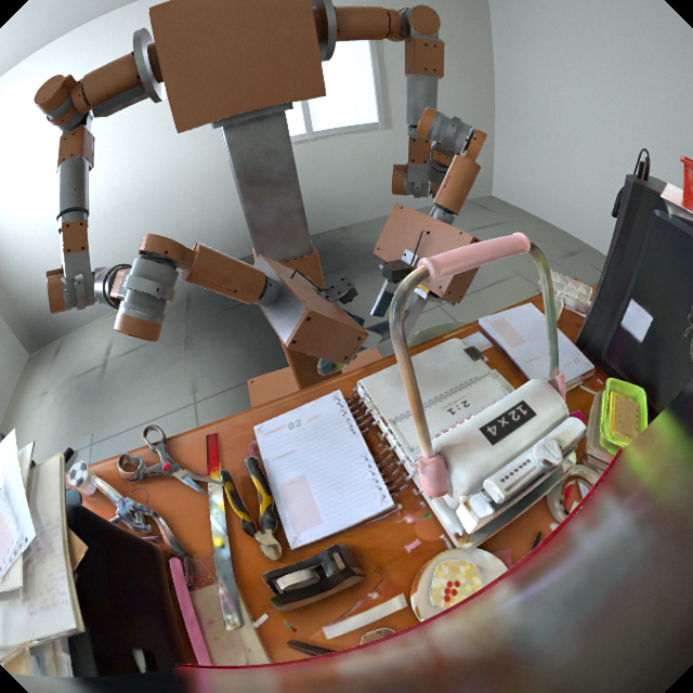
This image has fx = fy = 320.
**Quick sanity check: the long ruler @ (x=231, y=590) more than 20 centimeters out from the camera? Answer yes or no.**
yes

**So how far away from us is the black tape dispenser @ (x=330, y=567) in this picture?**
31.0 centimeters or so.

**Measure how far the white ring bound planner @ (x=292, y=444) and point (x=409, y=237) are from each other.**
About 35.0 centimeters.

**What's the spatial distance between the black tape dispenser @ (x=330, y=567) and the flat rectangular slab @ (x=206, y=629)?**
roughly 20.3 centimeters

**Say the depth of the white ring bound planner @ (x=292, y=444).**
Estimated at 47.7 centimeters.

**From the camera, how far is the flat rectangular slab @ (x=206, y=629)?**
About 27.9 centimeters from the camera.

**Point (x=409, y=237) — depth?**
It's about 43.0 centimeters away.

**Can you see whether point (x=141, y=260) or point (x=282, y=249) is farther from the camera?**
I think point (x=282, y=249).

